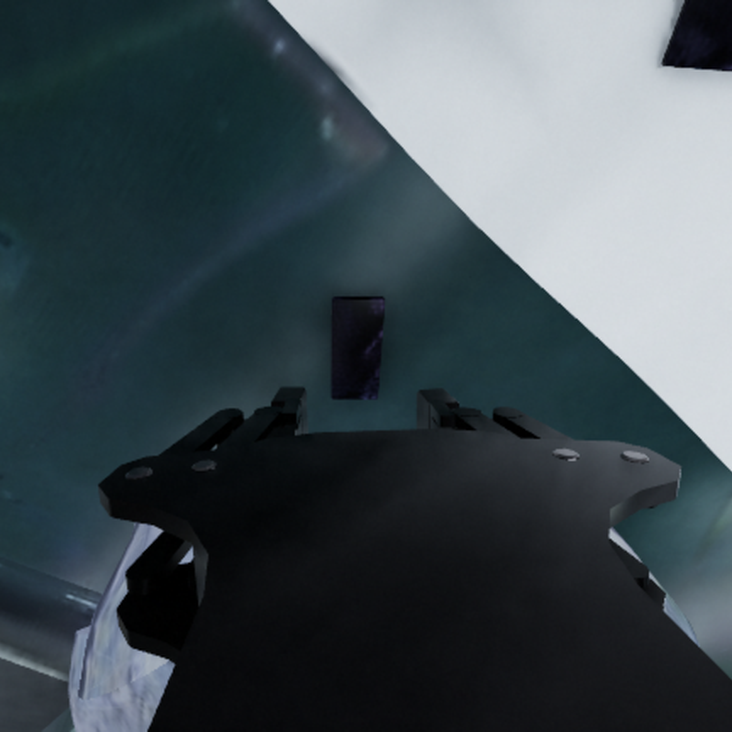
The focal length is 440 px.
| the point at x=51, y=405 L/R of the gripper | left |
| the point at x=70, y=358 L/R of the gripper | left |
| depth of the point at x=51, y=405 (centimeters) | 16.7 |
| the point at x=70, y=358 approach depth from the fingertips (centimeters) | 1.7 |
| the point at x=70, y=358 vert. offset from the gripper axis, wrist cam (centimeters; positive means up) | +1.5 |
